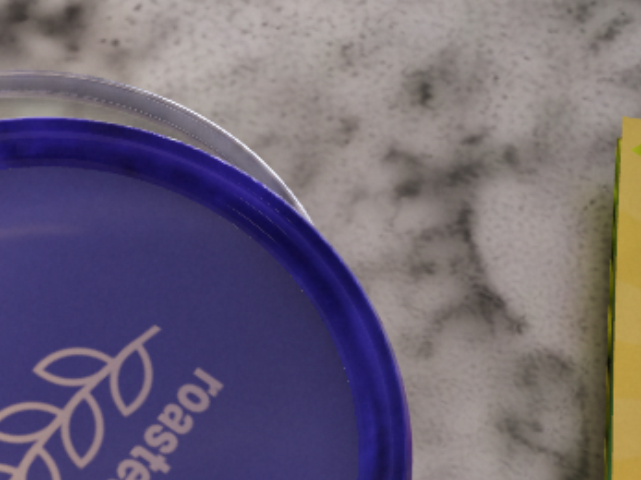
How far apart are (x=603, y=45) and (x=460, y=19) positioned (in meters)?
0.03

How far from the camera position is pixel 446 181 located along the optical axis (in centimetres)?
32.2

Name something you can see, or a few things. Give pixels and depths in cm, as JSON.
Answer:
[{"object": "blue lid", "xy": [141, 408], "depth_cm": 21.1}]

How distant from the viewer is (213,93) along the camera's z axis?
0.33 m

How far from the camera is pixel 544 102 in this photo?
33.5 centimetres

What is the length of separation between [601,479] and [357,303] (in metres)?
0.09

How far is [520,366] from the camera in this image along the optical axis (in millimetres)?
301

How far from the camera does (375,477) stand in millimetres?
211

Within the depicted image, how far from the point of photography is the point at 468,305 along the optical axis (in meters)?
0.31

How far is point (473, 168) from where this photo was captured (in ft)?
1.06

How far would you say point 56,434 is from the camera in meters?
0.21

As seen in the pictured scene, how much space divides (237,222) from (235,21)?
4.65 inches

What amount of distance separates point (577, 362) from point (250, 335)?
10.0 cm

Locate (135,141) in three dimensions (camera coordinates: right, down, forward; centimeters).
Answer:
(-2.4, -1.3, 22.6)

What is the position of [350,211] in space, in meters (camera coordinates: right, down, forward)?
(0.005, -0.005, 0.315)
